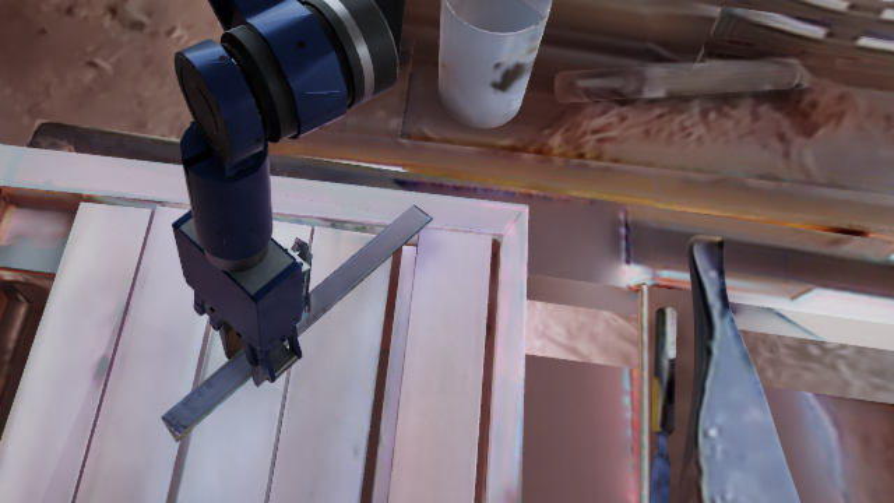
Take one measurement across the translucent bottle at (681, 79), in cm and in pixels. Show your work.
Actual size ~ 34.4 cm
Opposite edges: (554, 87), (800, 72)
Size in pixels = sqrt((800 - 554)**2 + (87 - 72)**2) = 246 px
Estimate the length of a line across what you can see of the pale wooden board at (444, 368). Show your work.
Actual size ~ 7.0 cm
Opposite edges: (402, 364), (483, 373)
Size in pixels = sqrt((483 - 402)**2 + (373 - 364)**2) = 81 px
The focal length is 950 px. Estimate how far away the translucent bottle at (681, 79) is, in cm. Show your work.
Depth = focal length * actual size / size in pixels = 950 * 34.4 / 246 = 132.8 cm
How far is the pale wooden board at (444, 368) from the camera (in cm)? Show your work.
Depth = focal length * actual size / size in pixels = 950 * 7.0 / 81 = 82.1 cm
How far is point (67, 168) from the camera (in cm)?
91.8
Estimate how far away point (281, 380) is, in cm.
82.8
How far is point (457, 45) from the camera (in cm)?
111.1
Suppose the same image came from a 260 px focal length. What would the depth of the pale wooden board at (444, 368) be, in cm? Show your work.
Depth = focal length * actual size / size in pixels = 260 * 7.0 / 81 = 22.5 cm
